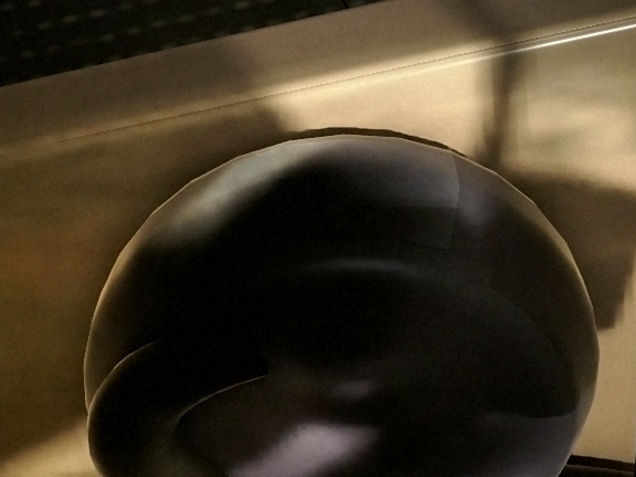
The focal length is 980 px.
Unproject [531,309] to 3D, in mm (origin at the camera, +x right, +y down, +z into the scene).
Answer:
(31, 10, 142)

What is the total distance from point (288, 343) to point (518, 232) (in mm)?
37

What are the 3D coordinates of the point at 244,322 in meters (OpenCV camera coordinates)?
(-0.010, 0.012, 0.136)

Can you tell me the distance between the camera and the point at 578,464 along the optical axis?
200 mm

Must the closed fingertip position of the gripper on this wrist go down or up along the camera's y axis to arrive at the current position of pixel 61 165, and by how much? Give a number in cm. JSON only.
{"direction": "up", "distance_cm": 3.3}

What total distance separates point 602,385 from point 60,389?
10.2cm

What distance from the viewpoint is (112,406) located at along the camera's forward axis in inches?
5.55

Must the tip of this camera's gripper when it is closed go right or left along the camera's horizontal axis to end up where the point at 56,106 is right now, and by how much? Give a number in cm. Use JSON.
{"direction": "left", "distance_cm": 4.0}

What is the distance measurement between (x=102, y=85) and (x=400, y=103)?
0.167ft

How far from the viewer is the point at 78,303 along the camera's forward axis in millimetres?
171

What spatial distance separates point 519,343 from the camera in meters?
0.143

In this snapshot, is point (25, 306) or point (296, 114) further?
point (25, 306)

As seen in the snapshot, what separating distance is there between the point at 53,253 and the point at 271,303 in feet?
0.157

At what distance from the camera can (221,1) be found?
3.064ft

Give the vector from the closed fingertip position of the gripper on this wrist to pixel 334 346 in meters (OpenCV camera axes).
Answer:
(0.006, -0.006, 0.005)

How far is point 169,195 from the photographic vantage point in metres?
0.159

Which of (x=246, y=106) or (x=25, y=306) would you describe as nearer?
(x=246, y=106)

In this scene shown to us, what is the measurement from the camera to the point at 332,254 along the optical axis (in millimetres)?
134

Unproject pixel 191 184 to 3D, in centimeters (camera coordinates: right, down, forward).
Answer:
(-1.9, -0.8, 14.9)

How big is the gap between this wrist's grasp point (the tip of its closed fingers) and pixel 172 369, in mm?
17

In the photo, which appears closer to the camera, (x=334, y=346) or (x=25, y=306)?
(x=334, y=346)

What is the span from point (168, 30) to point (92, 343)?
0.832 meters

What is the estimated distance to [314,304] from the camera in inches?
5.38

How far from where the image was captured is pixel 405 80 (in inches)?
5.83

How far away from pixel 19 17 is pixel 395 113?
2.821 feet
